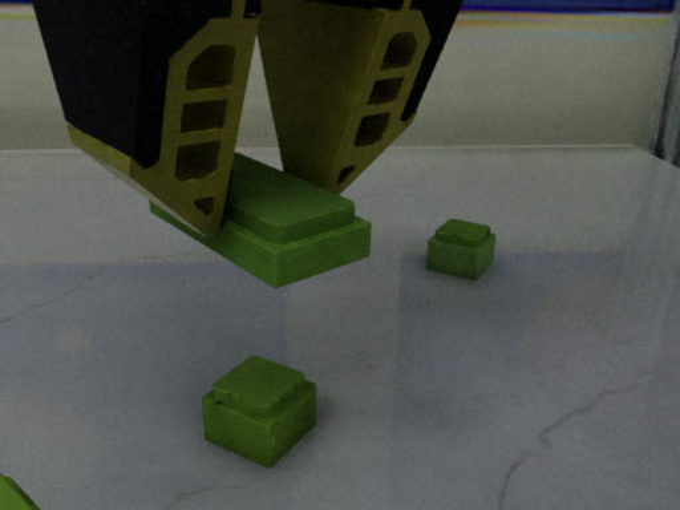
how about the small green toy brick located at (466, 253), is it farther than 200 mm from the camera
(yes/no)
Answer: yes
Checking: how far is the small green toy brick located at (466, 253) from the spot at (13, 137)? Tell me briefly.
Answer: Estimated: 468 mm.
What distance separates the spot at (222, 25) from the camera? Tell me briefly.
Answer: About 135 mm from the camera.
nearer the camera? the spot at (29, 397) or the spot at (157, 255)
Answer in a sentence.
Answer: The spot at (29, 397) is closer to the camera.
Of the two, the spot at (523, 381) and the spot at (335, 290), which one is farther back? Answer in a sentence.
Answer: The spot at (335, 290) is further away.
